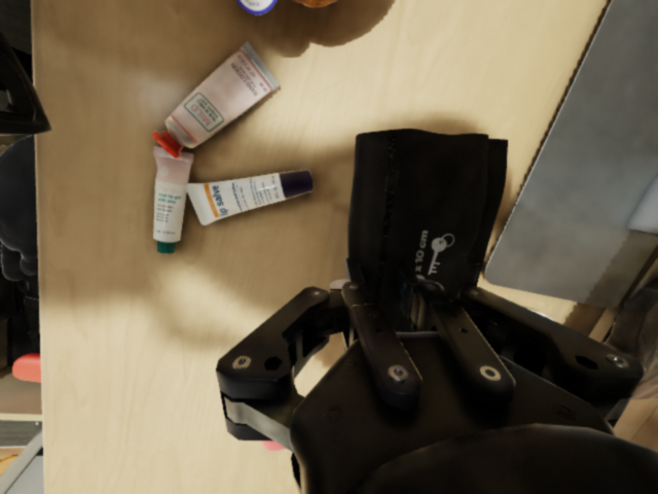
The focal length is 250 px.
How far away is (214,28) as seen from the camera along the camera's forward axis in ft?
0.494

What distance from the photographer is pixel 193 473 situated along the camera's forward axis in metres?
0.259

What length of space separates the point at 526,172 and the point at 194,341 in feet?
1.065

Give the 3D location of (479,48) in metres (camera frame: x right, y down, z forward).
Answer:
(0.110, -0.145, 0.185)

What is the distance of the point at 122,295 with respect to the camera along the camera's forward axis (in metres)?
0.189

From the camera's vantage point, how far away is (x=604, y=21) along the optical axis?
0.189 metres

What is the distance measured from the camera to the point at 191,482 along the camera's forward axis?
0.859 ft

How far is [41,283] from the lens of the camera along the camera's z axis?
0.574 ft

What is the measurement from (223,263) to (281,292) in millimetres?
52

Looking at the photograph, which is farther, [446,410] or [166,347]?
[166,347]

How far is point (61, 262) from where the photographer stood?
0.173 m

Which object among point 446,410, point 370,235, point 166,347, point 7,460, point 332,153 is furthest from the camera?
point 7,460

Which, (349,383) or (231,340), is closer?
(349,383)

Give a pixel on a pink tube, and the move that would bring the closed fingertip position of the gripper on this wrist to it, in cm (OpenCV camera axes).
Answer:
(199, 119), offset (-10.8, -9.3, -1.8)

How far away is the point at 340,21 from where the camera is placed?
16.2 centimetres

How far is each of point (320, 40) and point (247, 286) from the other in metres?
0.182

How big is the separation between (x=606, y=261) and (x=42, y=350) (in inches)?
20.60

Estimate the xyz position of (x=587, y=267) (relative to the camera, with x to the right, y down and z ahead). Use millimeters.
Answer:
(275, 21, 269)
